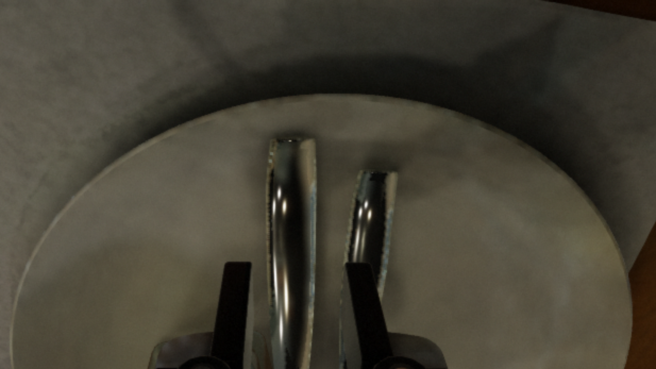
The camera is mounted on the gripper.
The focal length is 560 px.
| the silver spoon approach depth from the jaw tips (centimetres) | 2.7 |
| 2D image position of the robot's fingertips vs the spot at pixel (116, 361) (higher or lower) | higher |
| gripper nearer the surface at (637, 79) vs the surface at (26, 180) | surface at (26, 180) |
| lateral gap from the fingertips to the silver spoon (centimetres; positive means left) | 0.3 |
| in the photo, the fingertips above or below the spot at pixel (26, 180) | below |
